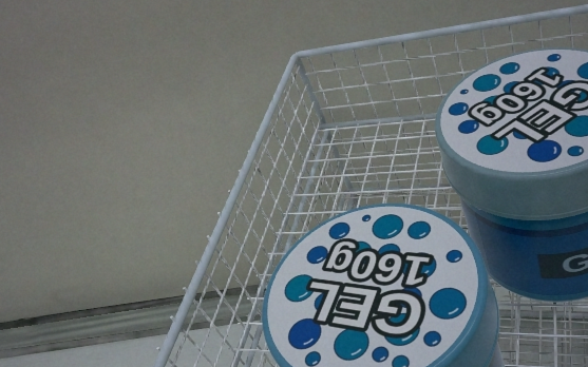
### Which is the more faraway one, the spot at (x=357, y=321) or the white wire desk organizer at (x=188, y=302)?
the white wire desk organizer at (x=188, y=302)

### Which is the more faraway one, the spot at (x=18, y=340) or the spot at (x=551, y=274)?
the spot at (x=18, y=340)

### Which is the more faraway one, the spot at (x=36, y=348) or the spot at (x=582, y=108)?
the spot at (x=36, y=348)

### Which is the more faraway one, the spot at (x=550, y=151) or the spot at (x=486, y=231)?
the spot at (x=486, y=231)

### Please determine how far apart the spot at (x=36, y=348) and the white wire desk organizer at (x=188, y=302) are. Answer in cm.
50.1 centimeters

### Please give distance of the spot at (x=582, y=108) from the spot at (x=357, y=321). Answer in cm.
10.0 centimeters

